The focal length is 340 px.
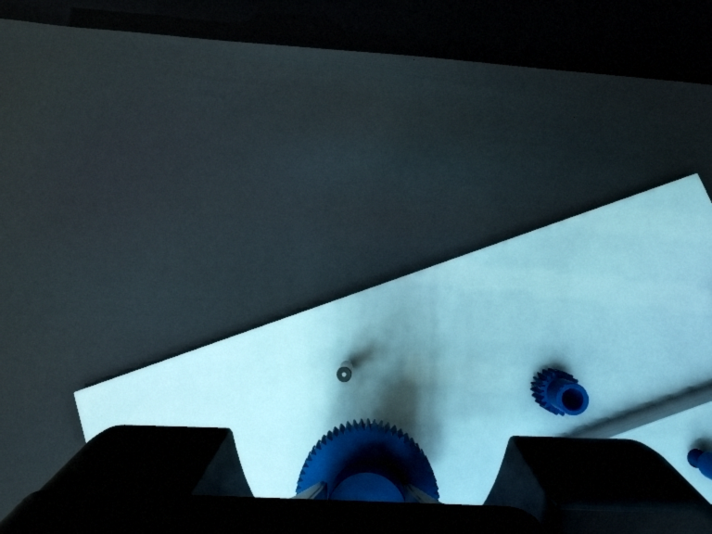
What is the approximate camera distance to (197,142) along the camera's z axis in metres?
0.215

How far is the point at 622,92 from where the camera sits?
0.210 meters

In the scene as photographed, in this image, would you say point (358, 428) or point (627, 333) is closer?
point (358, 428)

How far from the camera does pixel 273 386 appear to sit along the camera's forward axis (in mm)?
192

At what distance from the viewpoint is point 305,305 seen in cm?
20.3

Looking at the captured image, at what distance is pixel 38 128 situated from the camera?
219mm

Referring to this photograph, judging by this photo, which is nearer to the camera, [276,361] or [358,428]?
[358,428]

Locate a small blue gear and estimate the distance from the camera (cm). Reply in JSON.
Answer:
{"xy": [565, 399], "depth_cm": 18.0}

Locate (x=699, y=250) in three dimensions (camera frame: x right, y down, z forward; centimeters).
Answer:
(19.6, -0.9, 19.3)

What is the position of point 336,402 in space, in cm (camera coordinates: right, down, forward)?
(-1.1, 7.6, 19.0)

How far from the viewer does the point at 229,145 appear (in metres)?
0.214

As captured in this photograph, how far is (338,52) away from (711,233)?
24.7cm

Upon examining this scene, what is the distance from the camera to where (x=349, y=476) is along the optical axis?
0.138 metres

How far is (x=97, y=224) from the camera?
211mm

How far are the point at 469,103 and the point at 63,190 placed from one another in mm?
262

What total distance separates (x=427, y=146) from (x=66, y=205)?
0.755 feet

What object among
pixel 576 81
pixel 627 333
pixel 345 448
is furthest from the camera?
pixel 576 81

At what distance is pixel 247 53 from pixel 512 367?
0.830 ft
